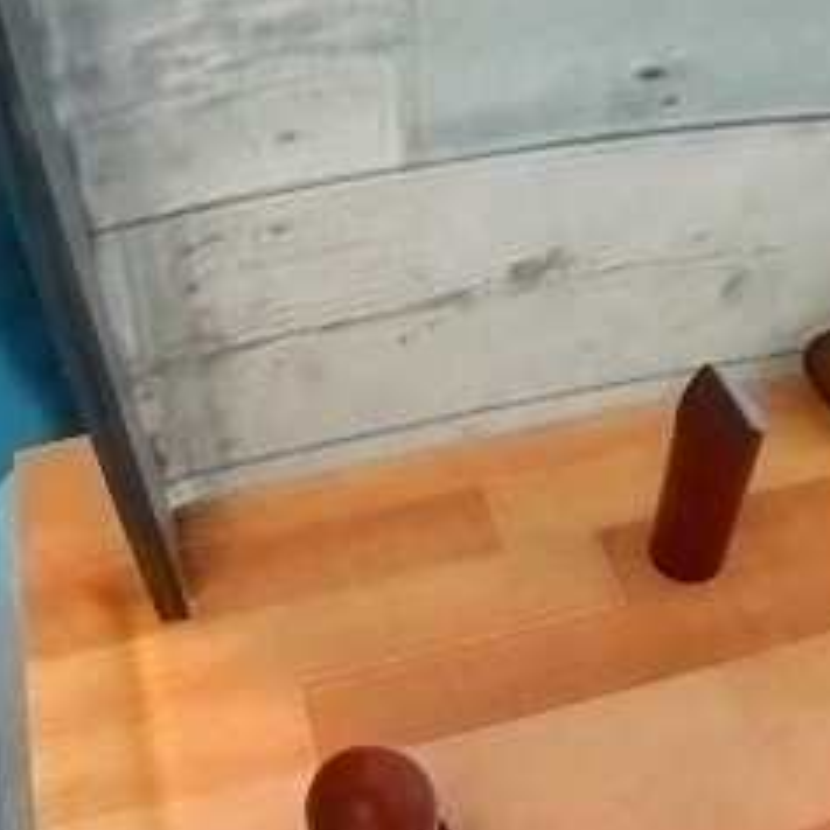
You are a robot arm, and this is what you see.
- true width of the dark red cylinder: 26 millimeters.
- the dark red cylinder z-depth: 330 millimeters.
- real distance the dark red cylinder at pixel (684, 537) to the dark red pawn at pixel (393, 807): 142 millimeters.
